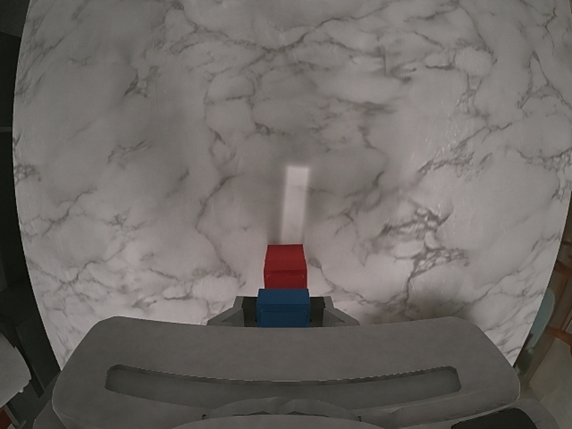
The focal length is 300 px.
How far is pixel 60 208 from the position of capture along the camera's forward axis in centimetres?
26.0

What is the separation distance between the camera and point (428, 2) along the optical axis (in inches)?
8.24

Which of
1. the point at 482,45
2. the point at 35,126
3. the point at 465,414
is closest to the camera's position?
the point at 465,414

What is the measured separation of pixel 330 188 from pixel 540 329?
65.8 centimetres

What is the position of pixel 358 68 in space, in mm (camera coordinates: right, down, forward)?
(63, -126, 229)

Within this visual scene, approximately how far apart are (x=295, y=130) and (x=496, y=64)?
223mm

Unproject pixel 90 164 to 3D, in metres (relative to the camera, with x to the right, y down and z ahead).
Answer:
(-0.195, -0.050, 0.249)

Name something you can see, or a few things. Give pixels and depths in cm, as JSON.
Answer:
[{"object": "red block", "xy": [278, 247], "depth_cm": 25.9}]

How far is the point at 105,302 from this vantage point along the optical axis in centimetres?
28.7

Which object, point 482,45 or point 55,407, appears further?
point 482,45

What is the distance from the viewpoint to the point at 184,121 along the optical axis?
9.49 inches

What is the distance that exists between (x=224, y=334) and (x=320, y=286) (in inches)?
6.41

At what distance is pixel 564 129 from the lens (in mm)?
233

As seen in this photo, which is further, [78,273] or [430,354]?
[78,273]

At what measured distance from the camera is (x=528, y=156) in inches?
9.59

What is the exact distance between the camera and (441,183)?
0.253m

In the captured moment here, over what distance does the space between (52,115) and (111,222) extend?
139 mm

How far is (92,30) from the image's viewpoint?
0.215 metres
